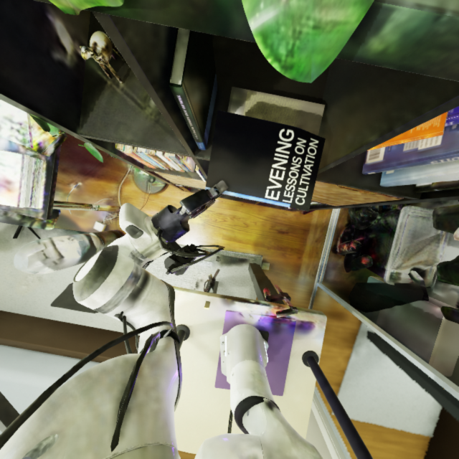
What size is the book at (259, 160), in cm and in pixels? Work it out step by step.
Real size ~ 23.4 cm
Edges: (211, 150), (317, 172)
Size in pixels = sqrt((317 - 211)**2 + (172 - 150)**2) = 108 px
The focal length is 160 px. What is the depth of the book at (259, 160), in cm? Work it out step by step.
Depth = focal length * real size / size in pixels = 160 * 23.4 / 108 = 34.7 cm
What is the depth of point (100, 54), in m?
0.381
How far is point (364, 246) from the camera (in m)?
1.544
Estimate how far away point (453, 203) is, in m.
1.220
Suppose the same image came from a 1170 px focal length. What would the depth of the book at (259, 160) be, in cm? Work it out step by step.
Depth = focal length * real size / size in pixels = 1170 * 23.4 / 108 = 253.5 cm
